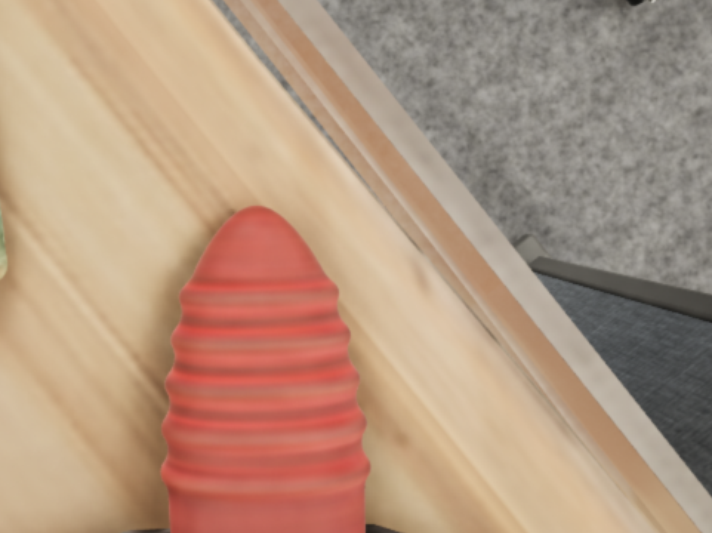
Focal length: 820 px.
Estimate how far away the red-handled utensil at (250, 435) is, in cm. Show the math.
Physical span ≈ 2.1 cm
Edge pixels: (162, 435), (362, 435)
Span in pixels = 362 − 162 = 200 px
Depth = focal length × physical span ÷ span in pixels = 820 × 2.1 ÷ 200 = 8.6 cm
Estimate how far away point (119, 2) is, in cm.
9.7
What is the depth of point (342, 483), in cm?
8.4
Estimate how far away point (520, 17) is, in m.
0.685
